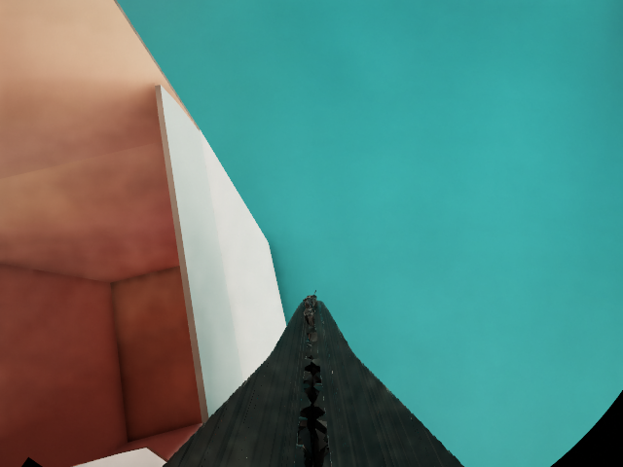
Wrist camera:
In the approach direction, what's the distance between the fingertips and point (251, 295)?
63 mm.
Point (505, 414) — how far ahead of the fingertips along the approach axis?
120 mm.
In the wrist cam view, is point (205, 254) up or down from where the gripper points, and by how much?
Up 10 mm.
What's the left-right and up-down distance between where the gripper is pointing and point (505, 414)?
Right 179 mm, then down 236 mm.
Does point (205, 254) appear on the left or right relative to the tool tip?
Left.
Along the approach direction, how far must the gripper still advance to reach point (205, 254)?
17 mm.
How far left/right must the TCP travel to sit in line with point (251, 295)?
Left 31 mm.
